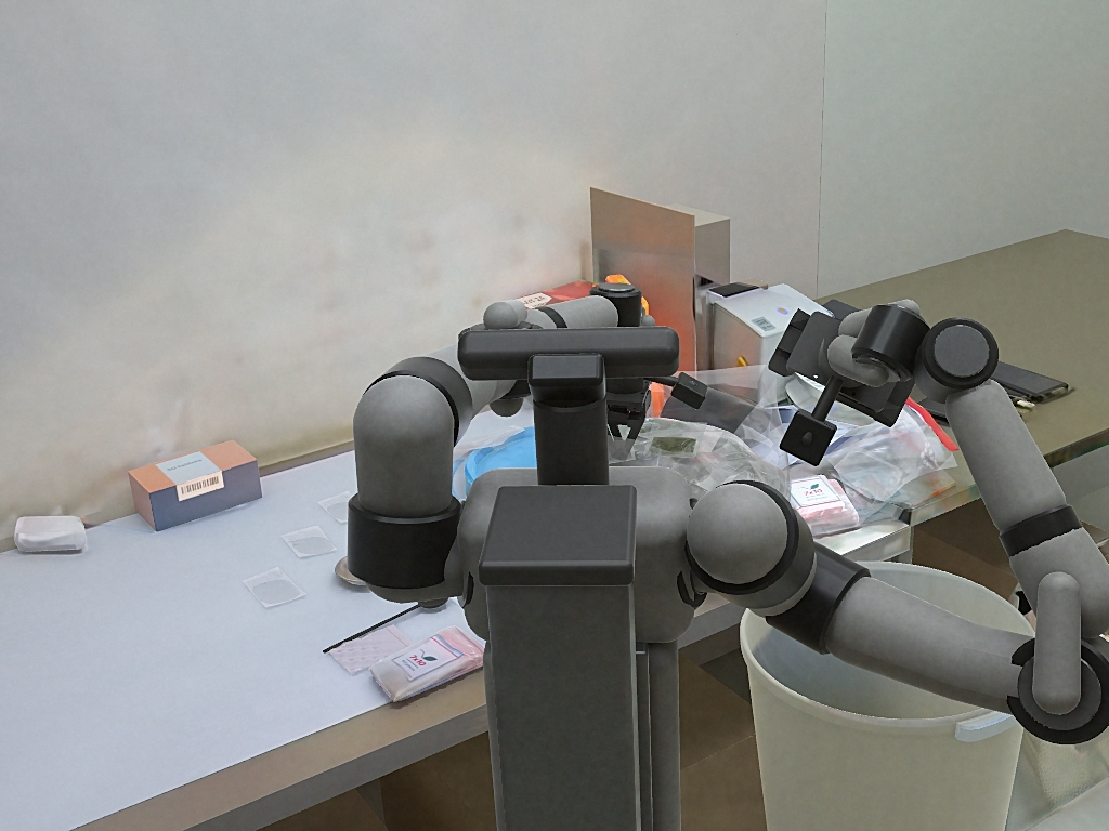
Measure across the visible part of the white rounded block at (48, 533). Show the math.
True size ≈ 10.7 cm
Opposite edges: (14, 533), (85, 533)
Size in pixels = 85 - 14 = 71 px
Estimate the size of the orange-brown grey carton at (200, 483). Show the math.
True size ≈ 19.4 cm
Opposite edges: (134, 503), (257, 467)
Size in pixels = √((257 - 134)² + (503 - 467)²) = 128 px
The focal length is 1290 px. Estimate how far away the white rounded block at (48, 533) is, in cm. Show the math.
Distance from the camera = focal length · true size / size in pixels = 1290 · 10.7 / 71 = 194.4 cm
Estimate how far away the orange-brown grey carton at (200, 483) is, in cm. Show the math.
Distance from the camera = focal length · true size / size in pixels = 1290 · 19.4 / 128 = 195.5 cm
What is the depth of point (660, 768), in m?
1.13
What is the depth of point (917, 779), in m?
1.38
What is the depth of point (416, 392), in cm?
104.3
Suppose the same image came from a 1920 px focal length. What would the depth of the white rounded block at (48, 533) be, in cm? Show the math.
Distance from the camera = focal length · true size / size in pixels = 1920 · 10.7 / 71 = 289.4 cm
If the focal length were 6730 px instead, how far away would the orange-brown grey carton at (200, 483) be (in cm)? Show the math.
Distance from the camera = focal length · true size / size in pixels = 6730 · 19.4 / 128 = 1020.0 cm
